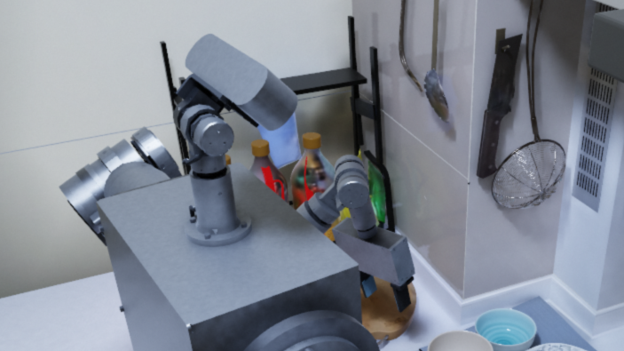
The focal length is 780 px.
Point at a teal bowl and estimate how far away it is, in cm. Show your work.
Pixel: (507, 333)
Edges: (490, 342), (525, 314)
Span in the image = sqrt((525 - 490)^2 + (342 - 314)^2) = 45 px
Real span ≈ 9.1 cm
Distance from the camera = focal length * real span / span in the image = 780 * 9.1 / 45 = 157.7 cm
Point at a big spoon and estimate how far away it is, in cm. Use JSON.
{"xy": [437, 93], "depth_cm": 140.6}
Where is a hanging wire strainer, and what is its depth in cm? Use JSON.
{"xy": [549, 191], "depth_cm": 146.5}
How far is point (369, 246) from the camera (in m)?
1.40
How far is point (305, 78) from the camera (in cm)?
171.1
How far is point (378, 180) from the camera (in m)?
1.73
